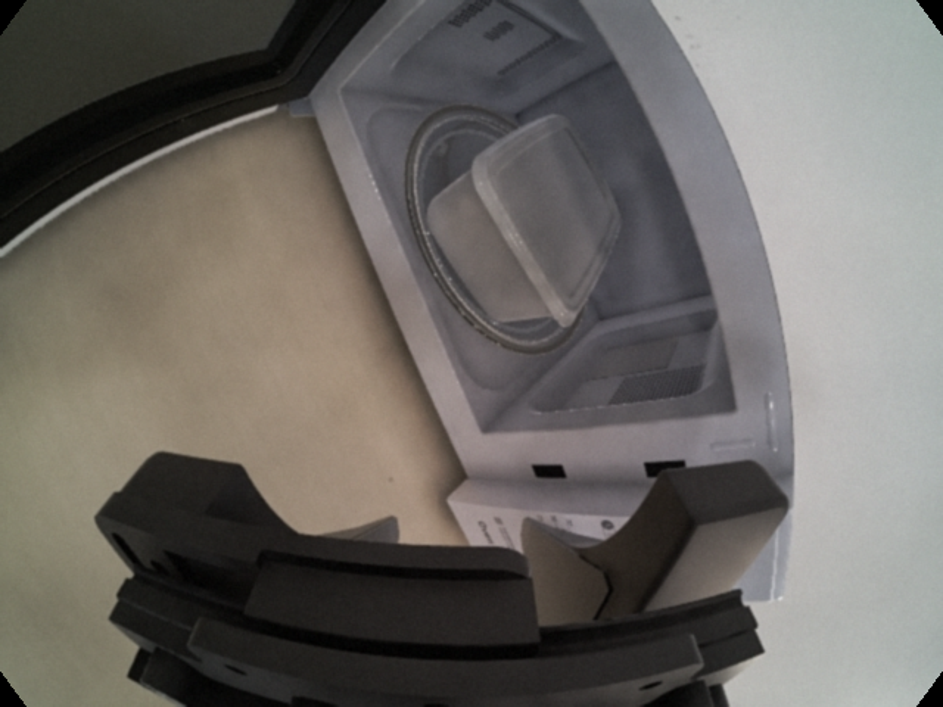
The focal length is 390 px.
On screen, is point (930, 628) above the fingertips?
No.
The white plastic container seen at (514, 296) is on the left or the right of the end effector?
Right.
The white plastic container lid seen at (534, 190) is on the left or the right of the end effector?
Right.
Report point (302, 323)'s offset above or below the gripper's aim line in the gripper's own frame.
Up by 0.039 m.
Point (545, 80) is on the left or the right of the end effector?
Right.
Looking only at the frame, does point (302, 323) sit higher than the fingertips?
Yes.
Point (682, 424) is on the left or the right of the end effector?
Right.
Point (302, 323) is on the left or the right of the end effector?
Left.
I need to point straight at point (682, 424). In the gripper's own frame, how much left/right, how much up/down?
Right by 0.115 m, then up by 0.017 m.
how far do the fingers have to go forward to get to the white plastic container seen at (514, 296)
~0.156 m.
